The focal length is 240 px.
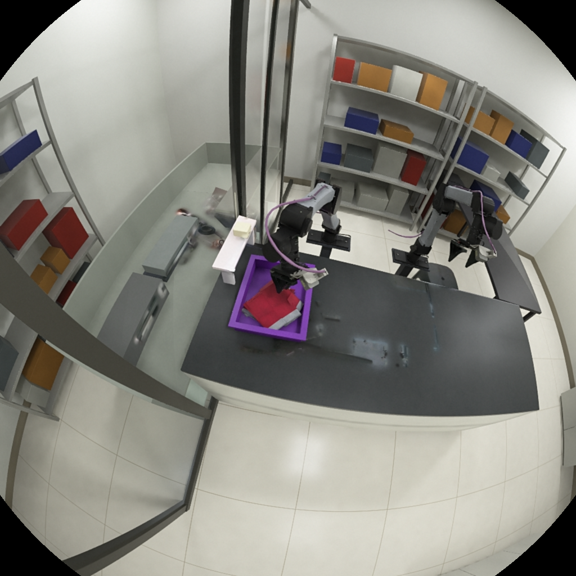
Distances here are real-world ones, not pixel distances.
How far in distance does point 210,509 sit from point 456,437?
1.760 metres

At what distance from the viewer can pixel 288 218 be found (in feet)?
2.095

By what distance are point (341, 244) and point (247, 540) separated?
1812 mm

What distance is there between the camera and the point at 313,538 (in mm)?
912

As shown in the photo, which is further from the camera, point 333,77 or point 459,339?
point 333,77

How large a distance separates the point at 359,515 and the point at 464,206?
2.479 metres

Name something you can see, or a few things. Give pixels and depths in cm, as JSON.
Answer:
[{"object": "red garment", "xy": [287, 309], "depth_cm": 92.8}]

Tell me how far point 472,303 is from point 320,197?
1.046 m

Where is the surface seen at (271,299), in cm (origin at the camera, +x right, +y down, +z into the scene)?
(-6.3, 4.4, 92.2)

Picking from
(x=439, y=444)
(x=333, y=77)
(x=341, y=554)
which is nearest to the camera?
(x=341, y=554)

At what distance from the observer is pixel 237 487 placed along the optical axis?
1.092m

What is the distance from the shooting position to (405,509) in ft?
3.281

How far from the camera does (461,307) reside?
3.440 feet

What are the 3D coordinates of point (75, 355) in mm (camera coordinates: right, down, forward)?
(-387, 122, 313)

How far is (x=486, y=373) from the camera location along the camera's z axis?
33.22 inches

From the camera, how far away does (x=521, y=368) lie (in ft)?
2.783

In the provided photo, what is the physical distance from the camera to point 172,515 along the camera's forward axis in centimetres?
74.3
